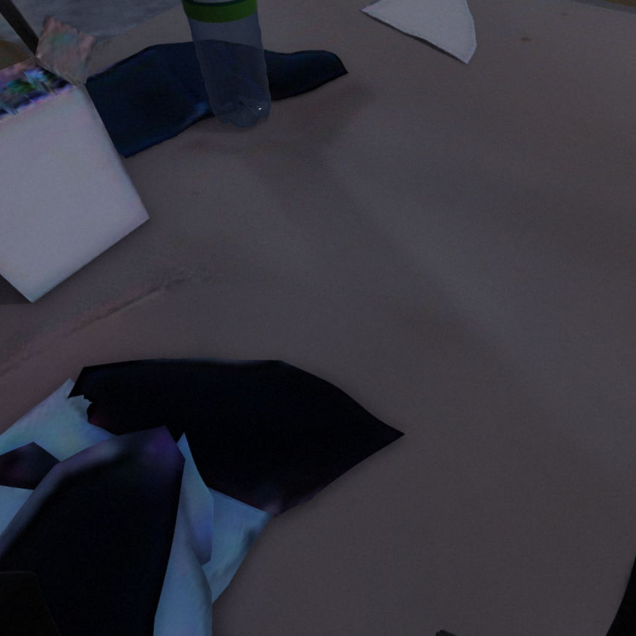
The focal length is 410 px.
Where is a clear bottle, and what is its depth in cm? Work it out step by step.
Location: (216, 30)
Opposite edges: (188, 22), (257, 11)
Apparent span = √((257 - 188)² + (22 - 11)²) = 70 px
True span ≈ 6.2 cm
Depth = focal length · true span / apparent span = 410 · 6.2 / 70 = 36.3 cm
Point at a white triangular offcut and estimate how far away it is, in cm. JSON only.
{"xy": [426, 4], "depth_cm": 63.4}
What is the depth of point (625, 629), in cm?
4.6
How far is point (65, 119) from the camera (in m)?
0.267
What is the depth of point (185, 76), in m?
0.503
